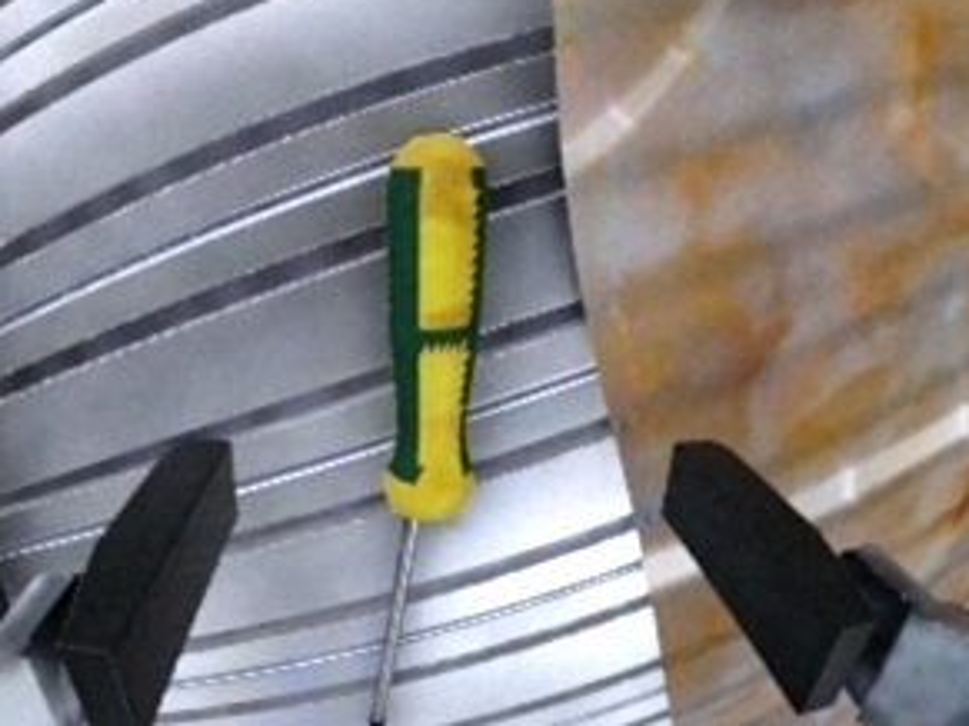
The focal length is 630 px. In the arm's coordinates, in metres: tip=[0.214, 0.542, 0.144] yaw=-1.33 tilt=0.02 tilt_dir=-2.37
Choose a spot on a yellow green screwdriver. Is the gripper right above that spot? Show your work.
Yellow green screwdriver: at (417, 298)
Going straight down, the gripper lands at: (434, 380)
Error right in the picture ≈ -0.005 m
Error up in the picture ≈ 0.022 m
Picture right, in the arm's axes = (cos(yaw), sin(yaw)) = (cos(-1.33), sin(-1.33)) = (0.238, -0.971)
Picture up, in the arm's axes = (-sin(yaw), cos(yaw)) = (0.971, 0.238)
Move = error right · picture right + error up · picture up = -0.005 · (0.238, -0.971) + 0.022 · (0.971, 0.238) = (0.020, 0.010) m
Target = tip + move = (0.214, 0.542) + (0.020, 0.010) = (0.234, 0.552) m
Distance to move = √(0.020² + 0.010²) = 0.022 m
Lined up (within 0.02 m)? 0.022 ≥ 0.02, so no
